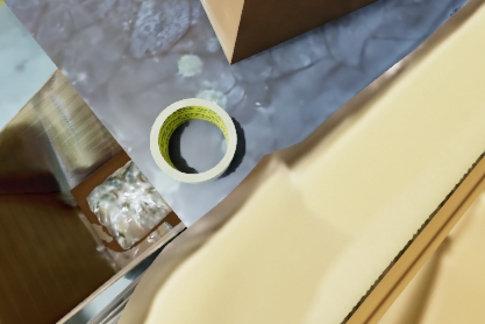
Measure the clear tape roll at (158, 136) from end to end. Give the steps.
True span: about 9.3 cm
Edge pixels: (151, 133), (235, 147)
Apparent span = sqrt((235 - 151)^2 + (147 - 133)^2) = 85 px
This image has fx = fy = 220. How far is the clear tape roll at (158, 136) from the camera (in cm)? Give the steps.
Distance = focal length * true span / apparent span = 220 * 9.3 / 85 = 24.1 cm
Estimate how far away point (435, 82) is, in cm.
13.9
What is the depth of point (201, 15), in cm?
33.1
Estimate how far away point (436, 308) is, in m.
0.087
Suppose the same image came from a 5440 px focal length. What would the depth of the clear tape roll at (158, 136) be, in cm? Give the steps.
Distance = focal length * true span / apparent span = 5440 * 9.3 / 85 = 595.2 cm
